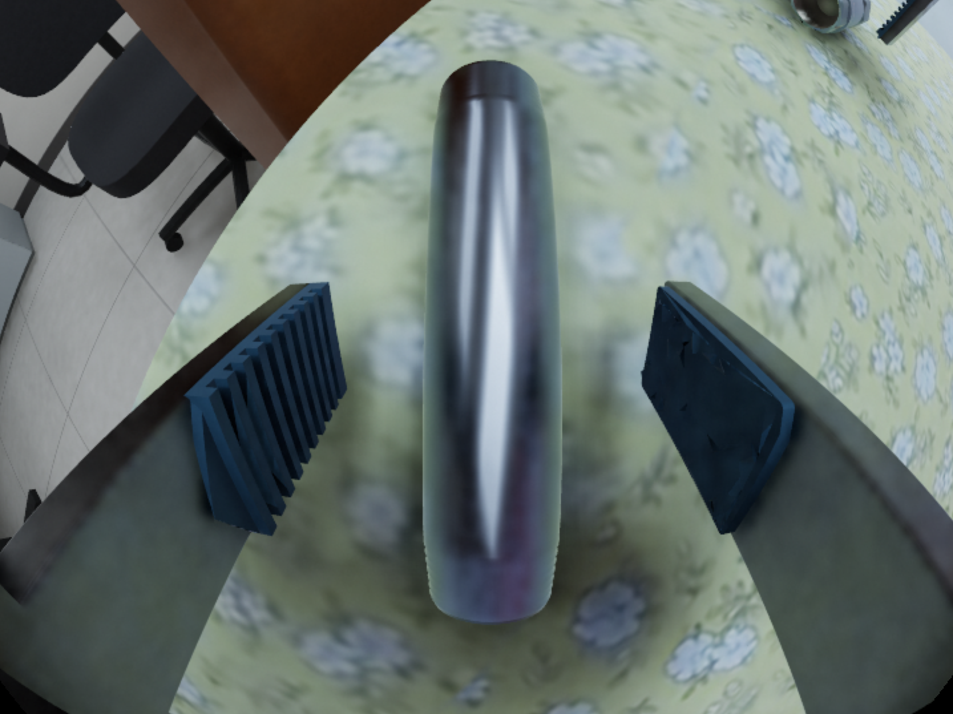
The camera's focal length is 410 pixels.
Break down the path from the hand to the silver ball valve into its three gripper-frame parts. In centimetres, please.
19.6 cm to the right, 15.3 cm up, 13.7 cm forward
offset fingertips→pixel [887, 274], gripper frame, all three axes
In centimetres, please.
17.6 cm to the right, 1.1 cm up, 4.6 cm forward
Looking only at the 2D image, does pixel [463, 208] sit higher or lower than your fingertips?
higher
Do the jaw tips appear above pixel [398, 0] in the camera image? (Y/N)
N
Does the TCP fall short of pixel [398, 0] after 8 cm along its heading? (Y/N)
Y
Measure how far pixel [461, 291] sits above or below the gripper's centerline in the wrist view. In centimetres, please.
0.6 cm up
